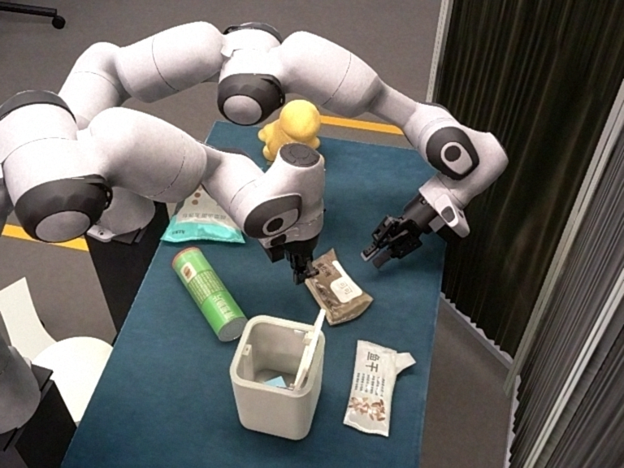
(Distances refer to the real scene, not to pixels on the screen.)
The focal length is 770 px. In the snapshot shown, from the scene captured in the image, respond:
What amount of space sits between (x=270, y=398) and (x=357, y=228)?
1.803 ft

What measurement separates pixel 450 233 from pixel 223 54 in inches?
21.65

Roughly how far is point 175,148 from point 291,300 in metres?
0.602

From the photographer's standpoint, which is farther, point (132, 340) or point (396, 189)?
point (396, 189)

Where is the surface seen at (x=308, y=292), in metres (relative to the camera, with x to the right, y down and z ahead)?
(-0.008, 0.122, 1.591)

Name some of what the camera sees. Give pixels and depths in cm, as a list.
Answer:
- green snack can [195,270]: 154.6 cm
- white snack bag [380,368]: 144.9 cm
- white bin [253,355]: 141.8 cm

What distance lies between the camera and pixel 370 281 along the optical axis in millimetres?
1611

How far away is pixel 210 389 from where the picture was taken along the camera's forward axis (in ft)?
4.732

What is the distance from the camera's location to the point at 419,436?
1.381 m

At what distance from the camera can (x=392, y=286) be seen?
5.258ft

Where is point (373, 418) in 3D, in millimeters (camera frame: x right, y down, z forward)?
(111, 334, 1386)

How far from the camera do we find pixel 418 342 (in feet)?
4.961

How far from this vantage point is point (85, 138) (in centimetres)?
100.6

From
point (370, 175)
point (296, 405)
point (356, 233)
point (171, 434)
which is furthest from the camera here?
point (370, 175)

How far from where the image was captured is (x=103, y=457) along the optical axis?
1354 mm

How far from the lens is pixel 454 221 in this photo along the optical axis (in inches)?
57.80

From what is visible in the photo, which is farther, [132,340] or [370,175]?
[370,175]

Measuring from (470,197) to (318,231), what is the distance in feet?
1.074
